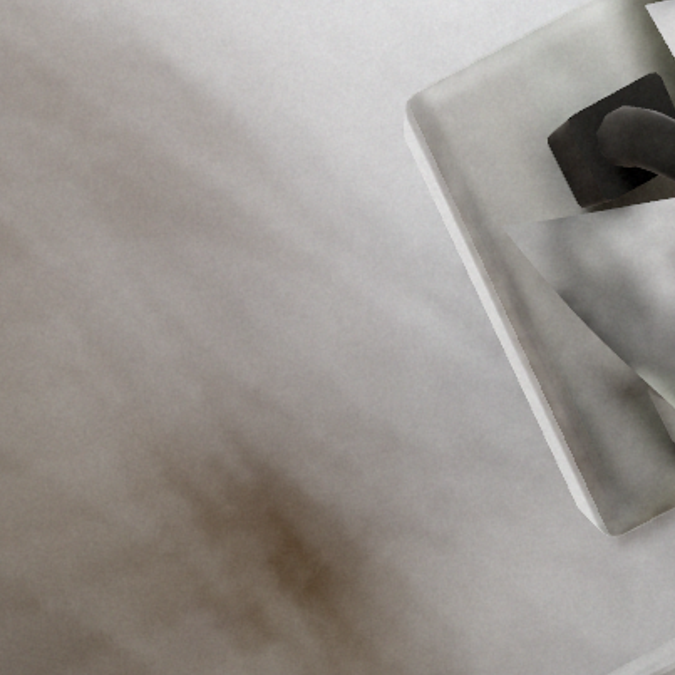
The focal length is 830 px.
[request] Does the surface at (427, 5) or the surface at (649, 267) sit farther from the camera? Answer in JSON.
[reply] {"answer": "surface at (427, 5)"}
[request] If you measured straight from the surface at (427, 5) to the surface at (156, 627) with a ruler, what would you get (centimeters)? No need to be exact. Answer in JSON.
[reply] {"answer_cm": 19}
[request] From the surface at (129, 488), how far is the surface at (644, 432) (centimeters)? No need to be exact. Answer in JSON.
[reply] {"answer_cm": 15}
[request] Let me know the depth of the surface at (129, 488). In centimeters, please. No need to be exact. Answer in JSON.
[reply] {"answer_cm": 25}
